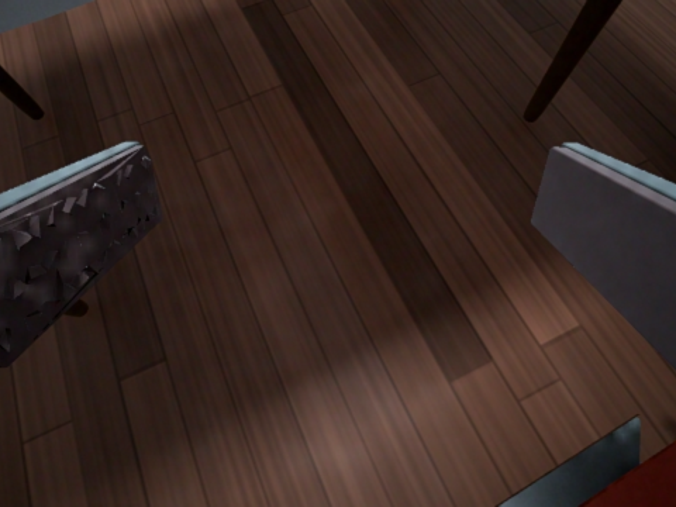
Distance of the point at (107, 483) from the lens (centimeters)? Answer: About 70.5 cm
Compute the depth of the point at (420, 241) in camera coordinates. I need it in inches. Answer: About 34.5 in
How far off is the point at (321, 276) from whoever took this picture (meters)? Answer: About 0.849 m
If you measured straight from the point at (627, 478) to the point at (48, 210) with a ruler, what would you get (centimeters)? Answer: About 62.3 cm
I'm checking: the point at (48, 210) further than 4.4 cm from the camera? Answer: Yes
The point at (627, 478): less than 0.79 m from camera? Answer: Yes
